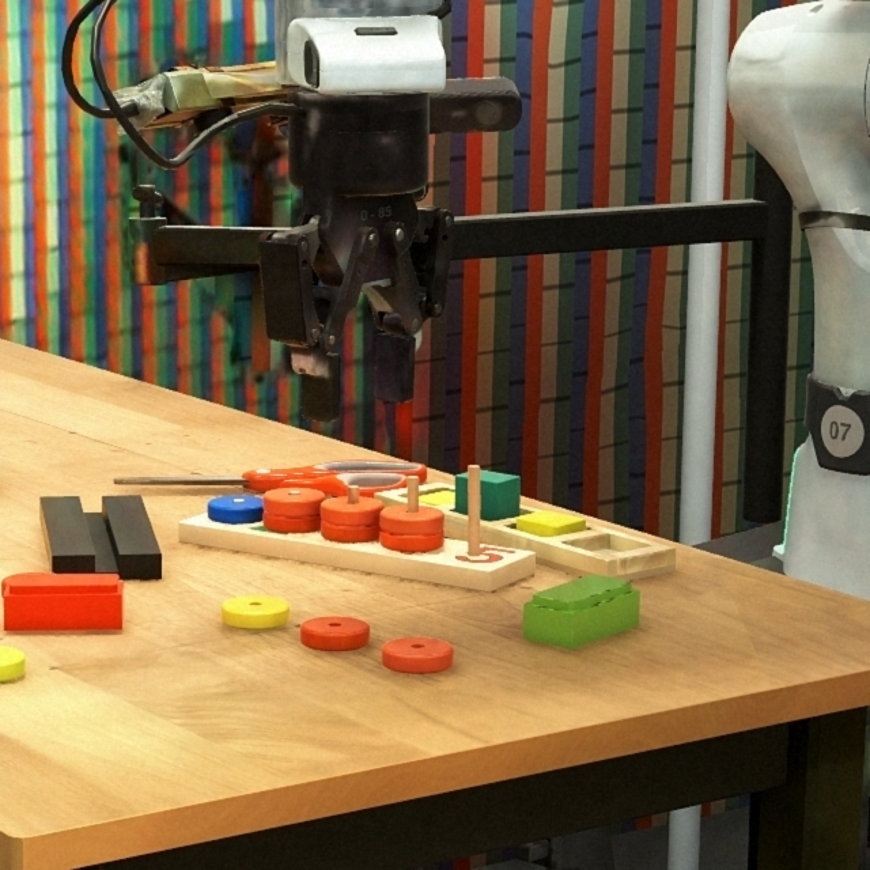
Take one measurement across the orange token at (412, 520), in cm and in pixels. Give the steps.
Actual span ~ 3.6 cm
Endpoints: (380, 520), (444, 520)
Apparent span = 444 - 380 = 64 px
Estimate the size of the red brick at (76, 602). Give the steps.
Actual span ~ 6.5 cm
Endpoints: (2, 602), (123, 602)
Apparent span = 123 - 2 = 121 px
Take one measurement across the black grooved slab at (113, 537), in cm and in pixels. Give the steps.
Actual span ~ 6.9 cm
Endpoints: (43, 539), (156, 537)
Apparent span = sqrt((156 - 43)**2 + (539 - 537)**2) = 113 px
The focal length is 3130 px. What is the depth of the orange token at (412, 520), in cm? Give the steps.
Depth = focal length * actual span / apparent span = 3130 * 3.6 / 64 = 176.1 cm
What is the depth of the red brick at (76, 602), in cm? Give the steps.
Depth = focal length * actual span / apparent span = 3130 * 6.5 / 121 = 168.1 cm
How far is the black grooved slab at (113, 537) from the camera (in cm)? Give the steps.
Depth = focal length * actual span / apparent span = 3130 * 6.9 / 113 = 191.1 cm
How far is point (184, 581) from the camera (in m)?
1.784
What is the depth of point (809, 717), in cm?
157.9
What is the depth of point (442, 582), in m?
1.768
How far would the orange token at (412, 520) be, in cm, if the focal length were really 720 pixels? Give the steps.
Depth = focal length * actual span / apparent span = 720 * 3.6 / 64 = 40.5 cm
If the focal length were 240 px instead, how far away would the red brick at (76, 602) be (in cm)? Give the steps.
Depth = focal length * actual span / apparent span = 240 * 6.5 / 121 = 12.9 cm
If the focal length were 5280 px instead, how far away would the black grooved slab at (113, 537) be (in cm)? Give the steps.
Depth = focal length * actual span / apparent span = 5280 * 6.9 / 113 = 322.4 cm
